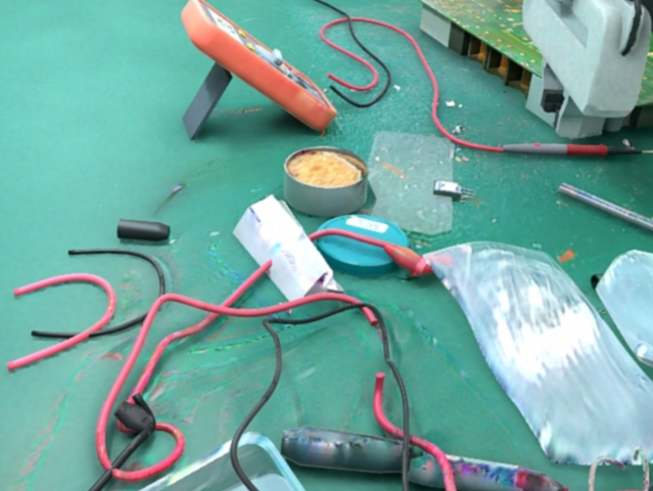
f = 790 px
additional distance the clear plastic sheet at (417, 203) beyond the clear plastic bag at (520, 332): 13.7 cm
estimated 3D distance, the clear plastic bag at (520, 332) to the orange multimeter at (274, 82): 30.8 cm
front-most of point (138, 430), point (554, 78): Point (138, 430)
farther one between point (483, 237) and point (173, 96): Point (173, 96)
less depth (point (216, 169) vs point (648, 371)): Point (648, 371)
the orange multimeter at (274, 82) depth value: 66.0 cm
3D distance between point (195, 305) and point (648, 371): 26.7 cm
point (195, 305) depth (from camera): 46.5 cm
